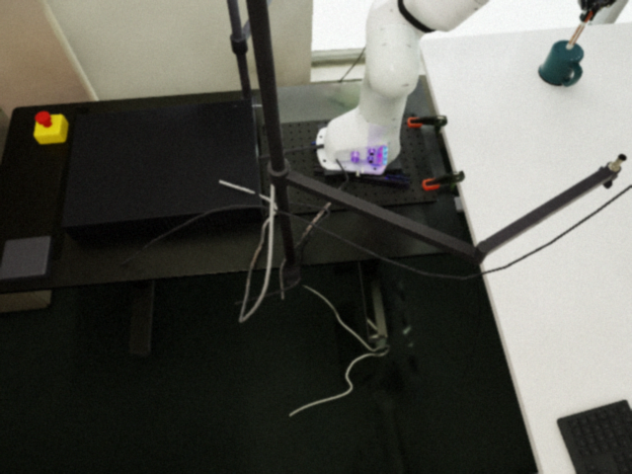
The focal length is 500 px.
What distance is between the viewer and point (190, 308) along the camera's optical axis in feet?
6.796

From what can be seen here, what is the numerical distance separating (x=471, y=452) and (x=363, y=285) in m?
0.728

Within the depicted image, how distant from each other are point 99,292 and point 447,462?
1539 mm

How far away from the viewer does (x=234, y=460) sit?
180.5cm

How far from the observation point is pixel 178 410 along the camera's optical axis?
6.177ft

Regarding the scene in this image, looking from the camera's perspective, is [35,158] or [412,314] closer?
[35,158]

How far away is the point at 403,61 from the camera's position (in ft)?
3.145

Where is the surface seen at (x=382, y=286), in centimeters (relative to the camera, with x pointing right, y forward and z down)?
(28.6, 213.2, 21.4)

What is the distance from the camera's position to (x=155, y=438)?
1.835 meters

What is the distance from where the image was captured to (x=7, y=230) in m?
1.271

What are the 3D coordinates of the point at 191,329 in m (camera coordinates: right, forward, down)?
(-0.510, 2.030, 0.377)

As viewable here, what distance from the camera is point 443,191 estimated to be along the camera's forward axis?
4.398 ft

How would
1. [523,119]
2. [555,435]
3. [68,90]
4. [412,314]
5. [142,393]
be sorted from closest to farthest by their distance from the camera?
[555,435] < [523,119] < [68,90] < [142,393] < [412,314]

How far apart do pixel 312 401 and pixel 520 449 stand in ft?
2.589

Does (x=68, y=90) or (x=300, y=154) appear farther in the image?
(x=68, y=90)

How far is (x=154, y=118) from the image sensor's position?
1355 mm

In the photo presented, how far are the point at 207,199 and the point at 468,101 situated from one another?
2.786 ft
